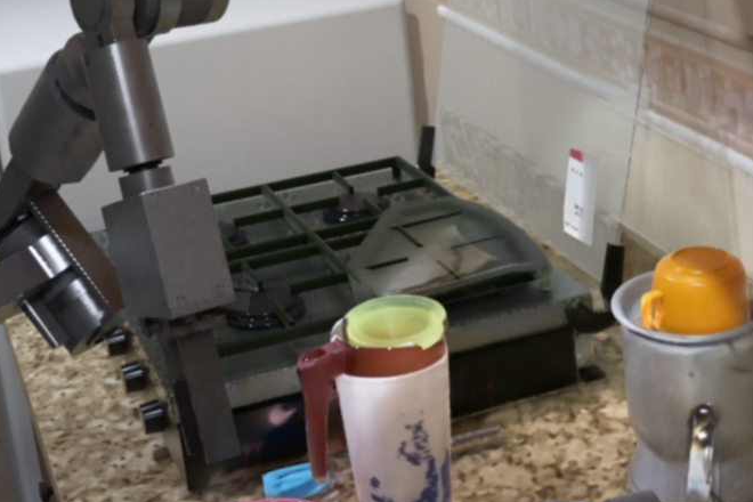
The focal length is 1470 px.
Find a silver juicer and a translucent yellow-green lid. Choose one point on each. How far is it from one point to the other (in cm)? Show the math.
Silver juicer: pixel (722, 382), depth ~ 121.6 cm
Translucent yellow-green lid: pixel (367, 324), depth ~ 123.7 cm
Gap across the image ~ 29.7 cm
Depth gap = 123.7 - 121.6 = 2.1 cm
Distance = sqrt(gap across the image**2 + depth gap**2) = sqrt(29.7**2 + 2.1**2) = 29.8 cm
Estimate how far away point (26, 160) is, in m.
1.151
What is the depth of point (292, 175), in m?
2.274
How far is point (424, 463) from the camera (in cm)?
120.5
